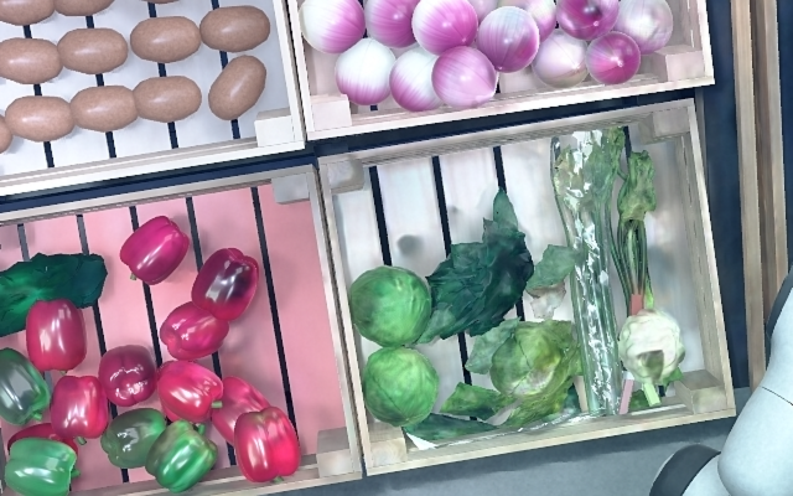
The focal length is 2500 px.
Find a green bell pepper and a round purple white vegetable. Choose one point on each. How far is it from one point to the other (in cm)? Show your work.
Green bell pepper: at (29, 475), depth ≈ 282.3 cm
Round purple white vegetable: at (512, 35), depth ≈ 262.3 cm
Difference in the image plane ≈ 71.9 cm
Depth difference = 282.3 - 262.3 = 20.0 cm
Straight-line distance = sqrt(difference in the image plane^2 + depth difference^2) = sqrt(71.9^2 + 20.0^2) = 74.6 cm
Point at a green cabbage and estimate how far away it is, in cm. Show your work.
Position in the image: (402, 304)
Opposite edges: (390, 266), (390, 346)
Size in the image = 346 - 266 = 80 px
Actual size ≈ 9.3 cm
Depth = focal length * actual size / size in the image = 2500 * 9.3 / 80 = 290.6 cm
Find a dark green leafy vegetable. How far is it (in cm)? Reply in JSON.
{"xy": [461, 285], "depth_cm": 289.7}
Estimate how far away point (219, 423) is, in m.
2.886
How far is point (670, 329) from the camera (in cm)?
292.3
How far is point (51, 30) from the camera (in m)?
2.732
